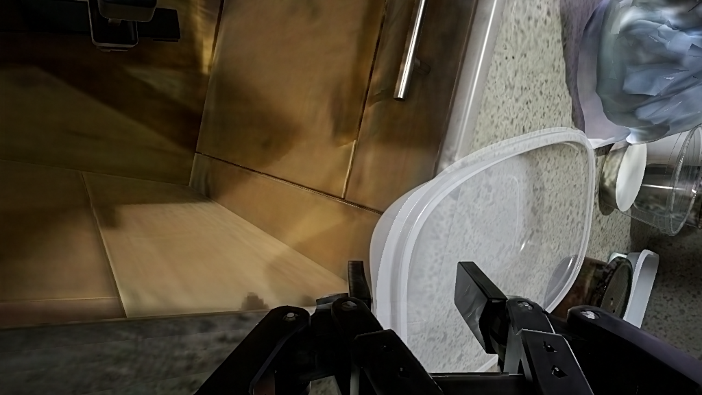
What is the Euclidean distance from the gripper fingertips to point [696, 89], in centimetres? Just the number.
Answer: 34.3
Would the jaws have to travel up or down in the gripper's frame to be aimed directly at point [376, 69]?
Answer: up
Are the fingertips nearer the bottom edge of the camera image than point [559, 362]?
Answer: no
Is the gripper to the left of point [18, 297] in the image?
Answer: no
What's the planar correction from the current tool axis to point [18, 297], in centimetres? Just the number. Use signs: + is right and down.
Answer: -22.4, 3.3
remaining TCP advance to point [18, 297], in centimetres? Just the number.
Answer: 5.1
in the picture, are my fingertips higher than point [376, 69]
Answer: no
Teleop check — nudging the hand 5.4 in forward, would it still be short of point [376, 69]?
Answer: yes
